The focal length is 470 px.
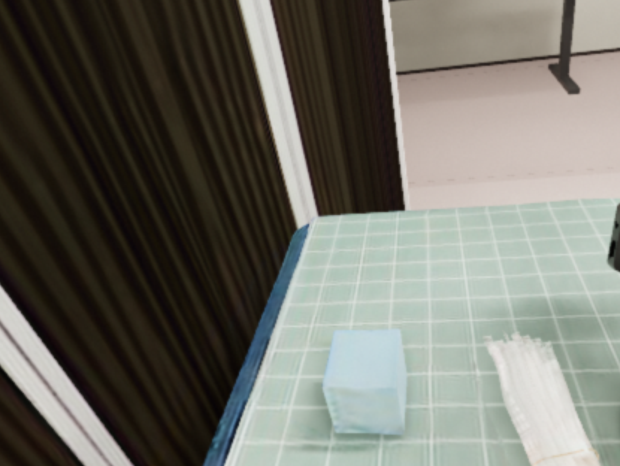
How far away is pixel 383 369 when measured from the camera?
0.42m

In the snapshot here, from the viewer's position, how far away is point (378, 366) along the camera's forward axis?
42.1 cm

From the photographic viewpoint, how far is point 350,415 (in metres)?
0.43

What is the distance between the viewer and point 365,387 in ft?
1.33

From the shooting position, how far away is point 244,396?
0.52 meters

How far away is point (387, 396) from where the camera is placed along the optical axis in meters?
0.41

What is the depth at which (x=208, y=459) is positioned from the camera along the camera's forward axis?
18.51 inches

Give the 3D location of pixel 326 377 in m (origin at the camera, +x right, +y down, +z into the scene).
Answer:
(0.019, 0.130, 0.426)

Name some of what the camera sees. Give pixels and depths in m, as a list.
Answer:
- blue block (374, 401): 0.414 m

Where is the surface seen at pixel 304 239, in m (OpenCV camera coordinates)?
(-0.002, 0.011, 0.762)

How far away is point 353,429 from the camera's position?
0.45 m
